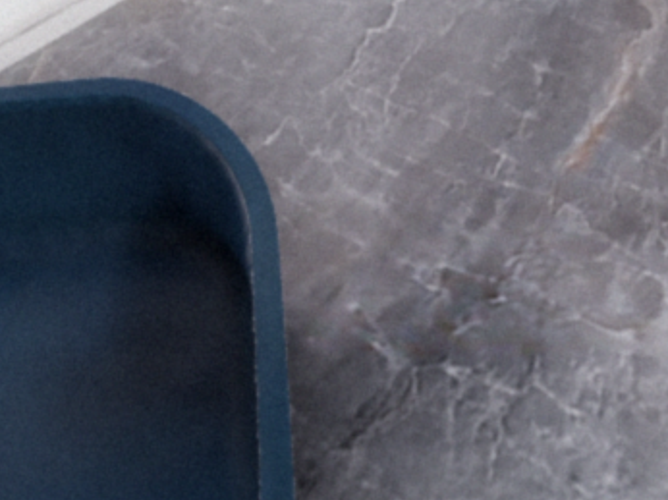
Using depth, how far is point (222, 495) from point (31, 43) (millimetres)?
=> 222
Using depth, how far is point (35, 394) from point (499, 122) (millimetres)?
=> 176
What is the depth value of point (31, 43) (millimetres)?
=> 256
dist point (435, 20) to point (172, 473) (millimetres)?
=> 185
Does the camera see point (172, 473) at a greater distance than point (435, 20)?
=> nope
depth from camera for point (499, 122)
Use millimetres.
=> 209
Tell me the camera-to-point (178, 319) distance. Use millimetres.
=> 181
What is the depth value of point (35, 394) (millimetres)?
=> 173
